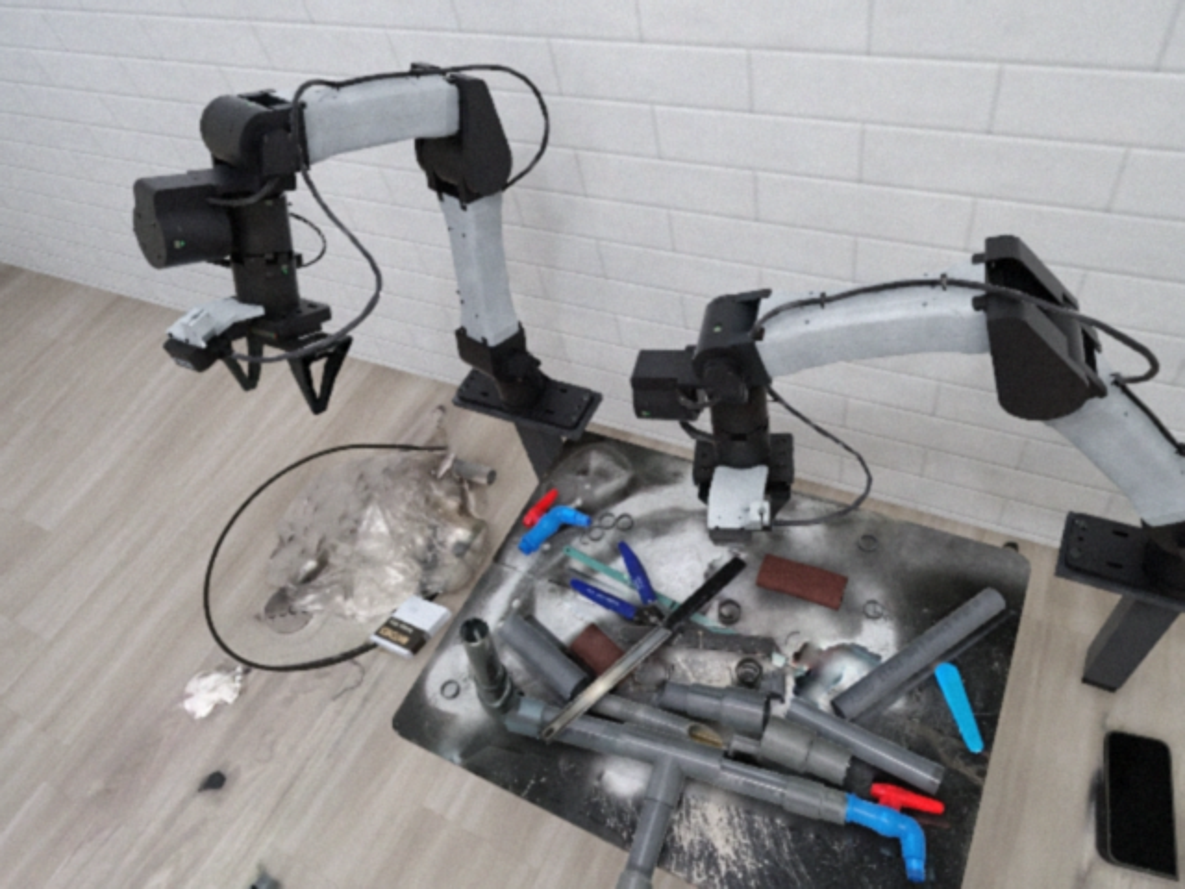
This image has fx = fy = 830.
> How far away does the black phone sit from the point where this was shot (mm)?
1003 mm
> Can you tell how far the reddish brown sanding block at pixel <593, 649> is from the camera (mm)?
944 mm
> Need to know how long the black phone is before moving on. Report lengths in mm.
156 mm
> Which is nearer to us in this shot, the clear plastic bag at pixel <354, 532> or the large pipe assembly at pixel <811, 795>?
The large pipe assembly
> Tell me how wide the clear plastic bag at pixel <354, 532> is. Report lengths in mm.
371 mm
